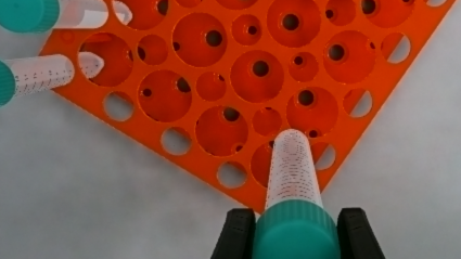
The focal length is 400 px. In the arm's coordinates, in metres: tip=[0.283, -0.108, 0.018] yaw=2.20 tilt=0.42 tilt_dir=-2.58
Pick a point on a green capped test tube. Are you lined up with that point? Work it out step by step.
Green capped test tube: at (37, 73)
Where the gripper would land: (286, 134)
Offset right in the picture ≈ -0.114 m
Offset up in the picture ≈ 0.031 m
Picture right, in the arm's axes = (cos(yaw), sin(yaw)) = (cos(2.20), sin(2.20)) = (-0.589, 0.808)
Picture up, in the arm's axes = (-sin(yaw), cos(yaw)) = (-0.808, -0.589)
Move = offset right * picture right + offset up * picture up = -0.114 * (-0.589, 0.808) + 0.031 * (-0.808, -0.589) = (0.042, -0.110) m
New position = tip + move = (0.283, -0.108) + (0.042, -0.110) = (0.325, -0.218) m
Length of the move = sqrt(0.042^2 + (-0.110)^2) = 0.118 m
Lined up (within 0.02 m)? 0.118 >= 0.02, so no
